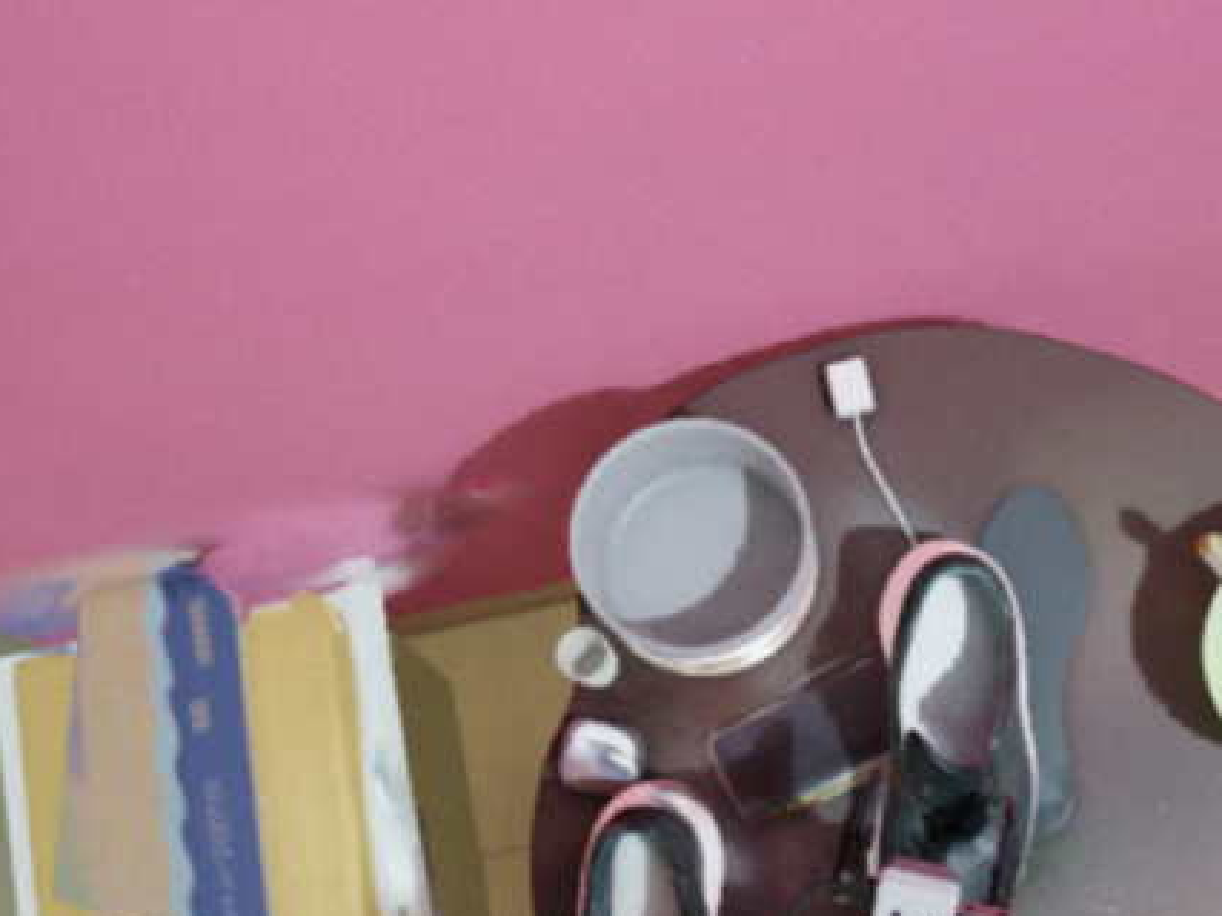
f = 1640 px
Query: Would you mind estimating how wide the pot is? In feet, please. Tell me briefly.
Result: About 0.6ft.
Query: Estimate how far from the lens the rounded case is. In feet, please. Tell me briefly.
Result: Somewhere near 4.0ft.
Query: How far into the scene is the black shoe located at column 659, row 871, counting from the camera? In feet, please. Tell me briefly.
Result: Looks like 3.9ft.
